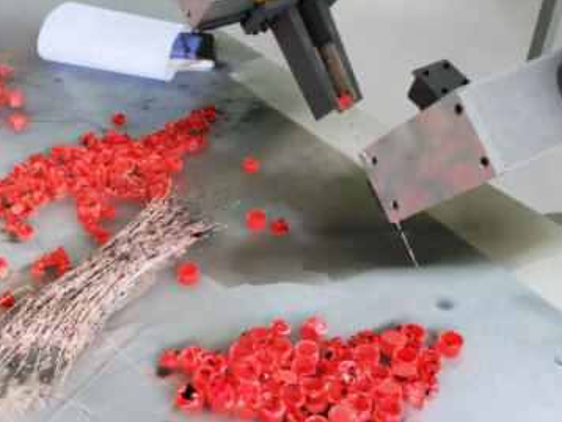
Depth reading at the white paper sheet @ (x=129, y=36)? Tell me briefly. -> Close to 77.1 centimeters.
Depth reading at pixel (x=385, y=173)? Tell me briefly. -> Close to 40.6 centimeters.
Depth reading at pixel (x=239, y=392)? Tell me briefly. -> Close to 41.3 centimeters.
